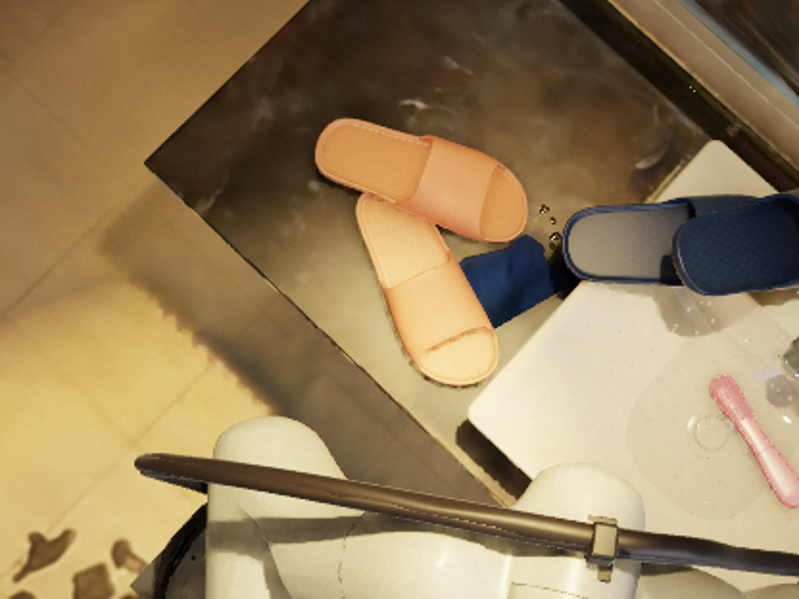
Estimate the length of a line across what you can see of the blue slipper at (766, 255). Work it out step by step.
Actual span ≈ 10.0 cm
Endpoints: (754, 201), (774, 289)
Apparent span = √((774 − 754)² + (289 − 201)²) = 90 px
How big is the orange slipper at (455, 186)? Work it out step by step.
Actual span ≈ 27.0 cm
Endpoints: (323, 131), (528, 217)
Apparent span = √((528 − 323)² + (217 − 131)²) = 222 px
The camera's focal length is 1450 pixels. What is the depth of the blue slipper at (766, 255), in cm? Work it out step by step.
Distance from the camera = focal length × actual span / apparent span = 1450 × 10.0 / 90 = 161.1 cm
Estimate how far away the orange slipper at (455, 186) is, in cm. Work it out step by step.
Distance from the camera = focal length × actual span / apparent span = 1450 × 27.0 / 222 = 176.4 cm
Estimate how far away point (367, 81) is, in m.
1.807
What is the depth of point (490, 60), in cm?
182.6
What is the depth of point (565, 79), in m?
1.829
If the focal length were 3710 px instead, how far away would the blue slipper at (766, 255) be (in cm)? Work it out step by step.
Distance from the camera = focal length × actual span / apparent span = 3710 × 10.0 / 90 = 412.2 cm
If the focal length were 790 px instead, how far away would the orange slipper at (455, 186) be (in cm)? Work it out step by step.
Distance from the camera = focal length × actual span / apparent span = 790 × 27.0 / 222 = 96.1 cm
